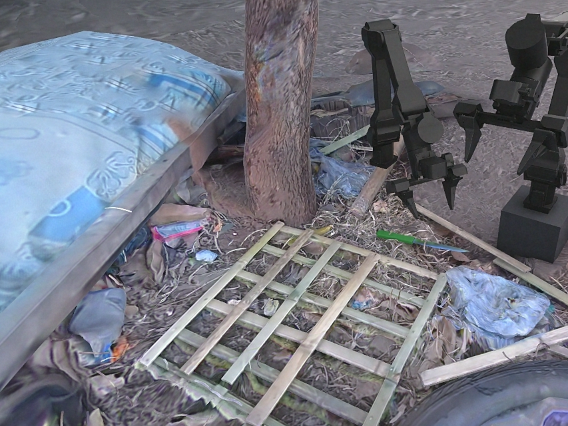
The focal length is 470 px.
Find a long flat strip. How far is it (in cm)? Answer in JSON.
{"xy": [559, 296], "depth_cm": 102.4}
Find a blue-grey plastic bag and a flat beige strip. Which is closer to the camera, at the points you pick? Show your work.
Blue-grey plastic bag: at (90, 321), depth: about 105.6 cm
Flat beige strip: at (488, 246), depth: about 116.9 cm
Compare the depths: 105.6 < 116.9
Answer: blue-grey plastic bag
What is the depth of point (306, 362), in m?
0.952
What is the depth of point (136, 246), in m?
1.247
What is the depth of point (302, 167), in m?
1.255
